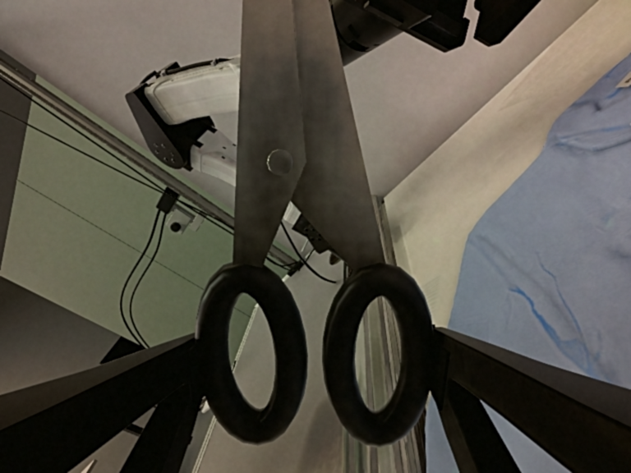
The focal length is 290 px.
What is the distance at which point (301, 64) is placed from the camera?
0.211 feet

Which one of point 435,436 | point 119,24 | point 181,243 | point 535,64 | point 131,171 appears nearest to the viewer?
point 435,436

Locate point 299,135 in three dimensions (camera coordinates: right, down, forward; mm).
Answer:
(-4, -23, 67)

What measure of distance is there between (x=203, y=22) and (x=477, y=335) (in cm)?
68.4

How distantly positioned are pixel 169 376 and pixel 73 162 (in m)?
1.50

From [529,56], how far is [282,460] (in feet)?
2.48

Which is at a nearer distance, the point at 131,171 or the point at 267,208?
the point at 267,208

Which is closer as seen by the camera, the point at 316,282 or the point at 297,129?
the point at 297,129

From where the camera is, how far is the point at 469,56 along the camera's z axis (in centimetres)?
52.3

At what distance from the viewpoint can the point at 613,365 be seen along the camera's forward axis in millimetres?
180

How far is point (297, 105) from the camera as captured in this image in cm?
6.5

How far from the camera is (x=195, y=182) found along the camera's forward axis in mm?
760

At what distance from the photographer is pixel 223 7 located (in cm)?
53.8

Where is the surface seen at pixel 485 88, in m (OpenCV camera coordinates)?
(0.318, -0.278, 0.547)

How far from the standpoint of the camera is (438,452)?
0.23 metres

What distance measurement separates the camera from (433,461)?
0.758 feet

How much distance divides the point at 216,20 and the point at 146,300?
1.48 meters
